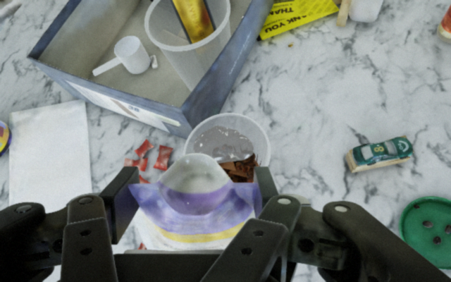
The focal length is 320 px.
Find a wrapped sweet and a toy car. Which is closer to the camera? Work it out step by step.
Wrapped sweet: at (142, 150), depth ≈ 49.9 cm
Toy car: at (373, 152), depth ≈ 39.4 cm
Depths: 39.4 < 49.9
Closer: toy car
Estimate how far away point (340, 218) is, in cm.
10.3
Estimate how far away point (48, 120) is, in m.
0.57
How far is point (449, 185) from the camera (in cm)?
40.8
